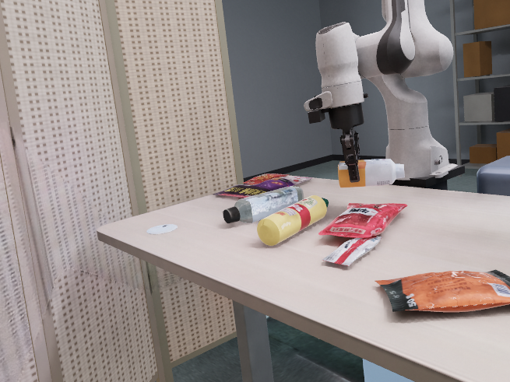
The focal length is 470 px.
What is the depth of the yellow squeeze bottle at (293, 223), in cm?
94.0
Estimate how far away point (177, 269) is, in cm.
88.7
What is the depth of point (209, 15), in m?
1.767
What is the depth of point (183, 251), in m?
0.953
